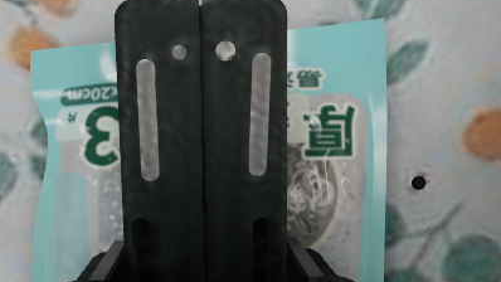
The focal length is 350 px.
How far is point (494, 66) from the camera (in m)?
0.16
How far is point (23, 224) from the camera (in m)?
0.17
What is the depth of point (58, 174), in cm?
15.3
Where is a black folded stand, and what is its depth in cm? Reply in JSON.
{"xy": [195, 124], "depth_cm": 12.7}
